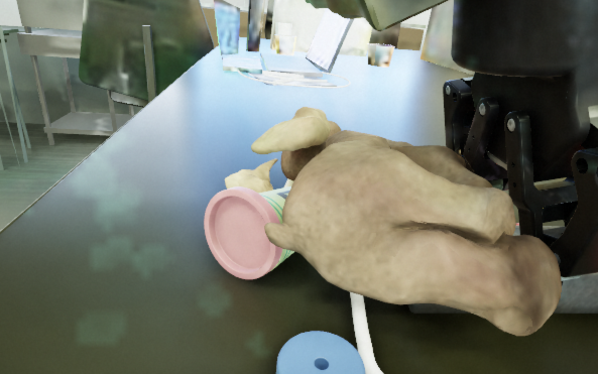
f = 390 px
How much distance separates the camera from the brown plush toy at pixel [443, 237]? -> 16.9 cm
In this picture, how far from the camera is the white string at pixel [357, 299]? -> 19.7 cm
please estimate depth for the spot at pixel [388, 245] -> 17.4 cm
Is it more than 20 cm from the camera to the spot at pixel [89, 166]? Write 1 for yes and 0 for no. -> 1
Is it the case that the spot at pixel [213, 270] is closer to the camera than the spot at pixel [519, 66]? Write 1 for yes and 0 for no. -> 0
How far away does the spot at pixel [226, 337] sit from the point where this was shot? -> 18.3 cm
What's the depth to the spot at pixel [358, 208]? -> 17.8 cm
